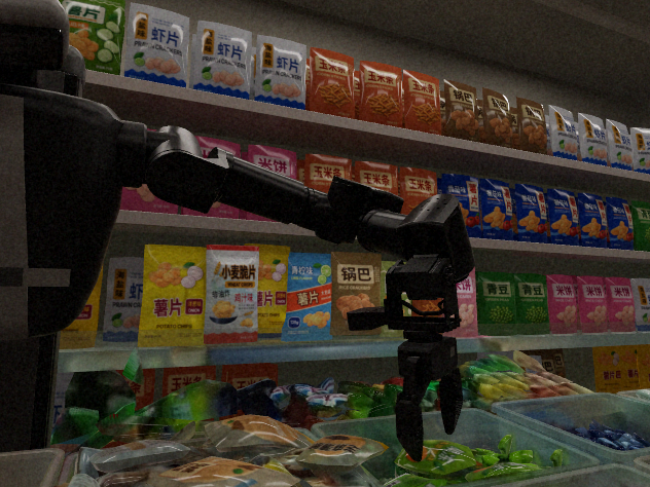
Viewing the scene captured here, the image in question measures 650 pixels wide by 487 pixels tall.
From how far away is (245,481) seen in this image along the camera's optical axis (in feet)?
1.667

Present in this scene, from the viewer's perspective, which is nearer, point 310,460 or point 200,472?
point 200,472

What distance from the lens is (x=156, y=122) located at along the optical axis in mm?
1760

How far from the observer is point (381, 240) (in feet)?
2.929

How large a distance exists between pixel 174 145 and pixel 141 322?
0.760 meters

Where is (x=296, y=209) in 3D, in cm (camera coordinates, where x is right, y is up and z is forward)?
(-4.6, 6.3, 96.0)

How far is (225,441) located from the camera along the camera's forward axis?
65.0cm

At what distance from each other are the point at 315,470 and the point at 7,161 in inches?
21.54

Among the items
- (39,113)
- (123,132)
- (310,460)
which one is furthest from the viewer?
(123,132)

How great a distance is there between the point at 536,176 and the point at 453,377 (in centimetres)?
168.3

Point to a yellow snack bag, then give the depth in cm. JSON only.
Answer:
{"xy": [172, 284], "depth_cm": 149.0}

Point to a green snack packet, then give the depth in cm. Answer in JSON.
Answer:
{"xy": [444, 460], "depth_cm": 71.2}

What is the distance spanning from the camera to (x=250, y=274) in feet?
5.065

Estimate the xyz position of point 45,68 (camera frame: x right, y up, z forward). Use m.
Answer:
(-0.361, 0.232, 0.746)

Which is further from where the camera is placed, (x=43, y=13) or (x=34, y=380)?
(x=34, y=380)

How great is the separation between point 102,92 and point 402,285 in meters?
1.123

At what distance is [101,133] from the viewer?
80.4 cm

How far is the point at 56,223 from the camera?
76.5 centimetres

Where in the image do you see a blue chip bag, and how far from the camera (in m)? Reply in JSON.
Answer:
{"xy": [316, 297], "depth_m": 1.622}

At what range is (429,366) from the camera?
700 millimetres
